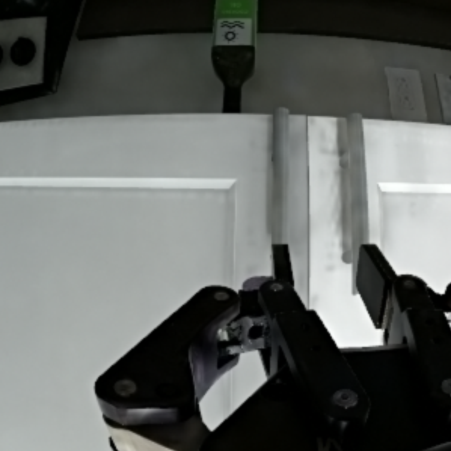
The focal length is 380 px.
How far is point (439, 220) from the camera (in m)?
0.288
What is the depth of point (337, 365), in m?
0.079
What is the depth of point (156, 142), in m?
0.296
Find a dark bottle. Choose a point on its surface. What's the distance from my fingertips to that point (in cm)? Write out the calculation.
Where the fingertips would meet: pixel (321, 262), depth ~ 17.0 cm
Dark bottle: pixel (236, 56), depth ~ 57.7 cm
Ahead = object depth - fingertip depth = 57.7 - 17.0 = 40.7 cm
Right of the fingertips ~ -5.5 cm
Down from the fingertips ~ -24.9 cm
Total distance = sqrt(ahead**2 + right**2 + down**2) = sqrt(40.7**2 + (-5.5)**2 + (-24.9)**2) = 48.0 cm
